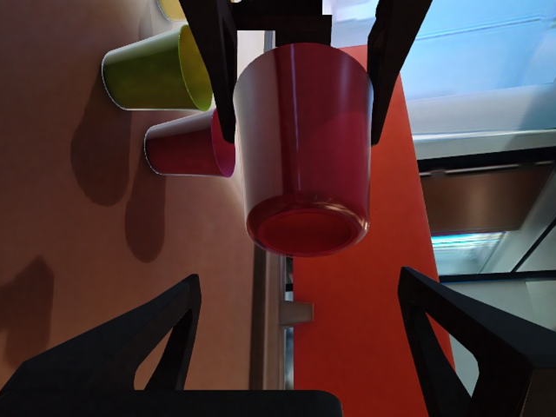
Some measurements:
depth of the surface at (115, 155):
35.1 cm
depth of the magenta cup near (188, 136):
38.1 cm
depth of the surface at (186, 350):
13.8 cm
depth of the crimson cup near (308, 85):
16.3 cm
